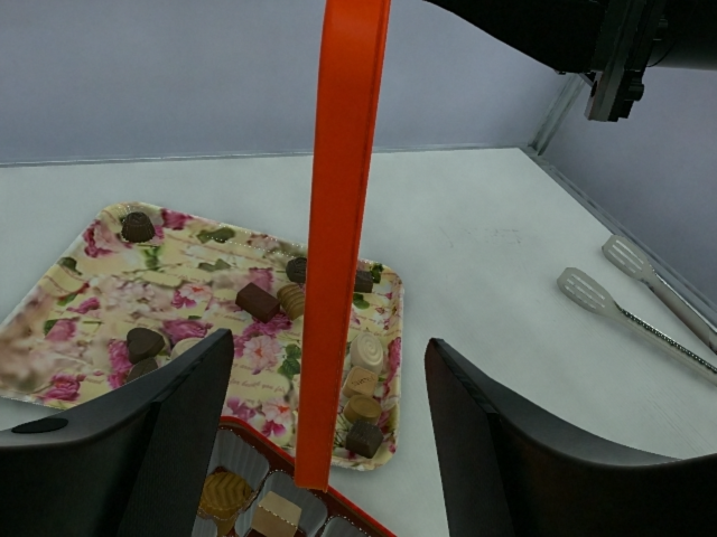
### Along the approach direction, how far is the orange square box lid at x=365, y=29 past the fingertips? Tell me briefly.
Approximately 0.6 in.

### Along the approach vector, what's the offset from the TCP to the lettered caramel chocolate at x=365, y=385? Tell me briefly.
About 3.6 in.

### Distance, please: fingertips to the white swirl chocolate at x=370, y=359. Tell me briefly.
9.6 in from the fingertips.

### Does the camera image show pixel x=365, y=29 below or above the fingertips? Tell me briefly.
In the camera image, pixel x=365, y=29 is above the fingertips.

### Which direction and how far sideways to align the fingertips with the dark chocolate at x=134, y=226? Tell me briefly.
Around 7.8 in left.

